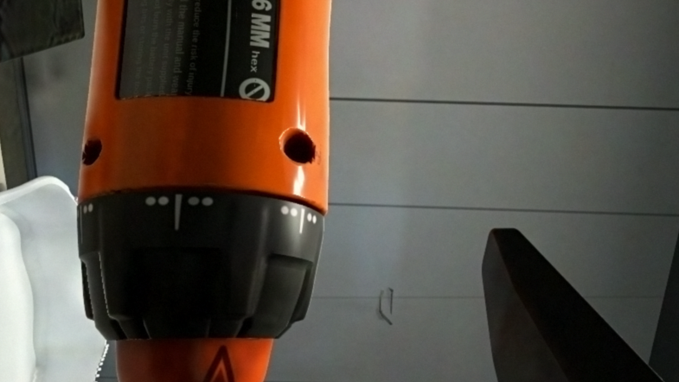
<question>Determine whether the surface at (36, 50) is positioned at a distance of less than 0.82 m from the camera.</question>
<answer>No.</answer>
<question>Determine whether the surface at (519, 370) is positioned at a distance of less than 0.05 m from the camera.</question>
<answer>No.</answer>
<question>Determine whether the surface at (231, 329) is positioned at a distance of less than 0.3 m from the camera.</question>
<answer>Yes.</answer>
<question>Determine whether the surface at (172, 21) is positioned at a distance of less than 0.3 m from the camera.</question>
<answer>Yes.</answer>
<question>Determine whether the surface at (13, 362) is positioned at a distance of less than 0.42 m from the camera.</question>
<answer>No.</answer>
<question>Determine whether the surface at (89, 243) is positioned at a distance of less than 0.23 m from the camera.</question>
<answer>Yes.</answer>
